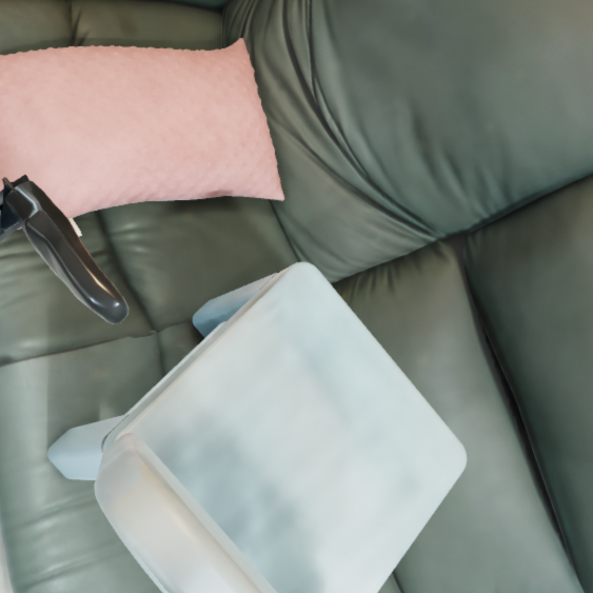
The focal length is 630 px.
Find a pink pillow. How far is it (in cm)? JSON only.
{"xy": [93, 141], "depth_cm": 84.4}
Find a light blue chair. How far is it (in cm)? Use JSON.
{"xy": [357, 461], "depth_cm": 64.9}
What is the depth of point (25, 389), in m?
0.835
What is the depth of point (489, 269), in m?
0.864
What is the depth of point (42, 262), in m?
0.881
